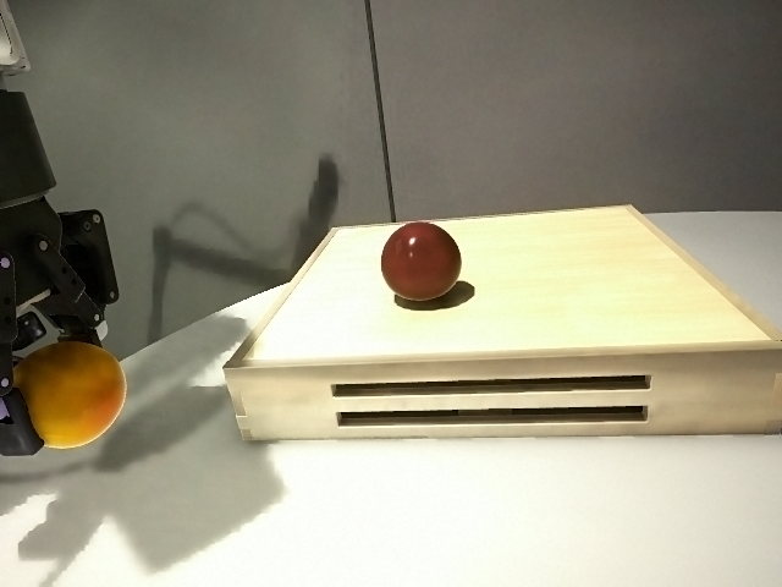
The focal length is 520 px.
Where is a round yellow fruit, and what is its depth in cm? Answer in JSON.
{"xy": [49, 377], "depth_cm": 26.8}
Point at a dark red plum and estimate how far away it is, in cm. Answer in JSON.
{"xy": [405, 262], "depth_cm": 33.0}
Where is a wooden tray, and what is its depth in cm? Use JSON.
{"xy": [541, 287], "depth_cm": 35.1}
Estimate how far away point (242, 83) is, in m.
1.199
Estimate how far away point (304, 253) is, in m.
1.339
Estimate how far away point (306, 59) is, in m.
1.133
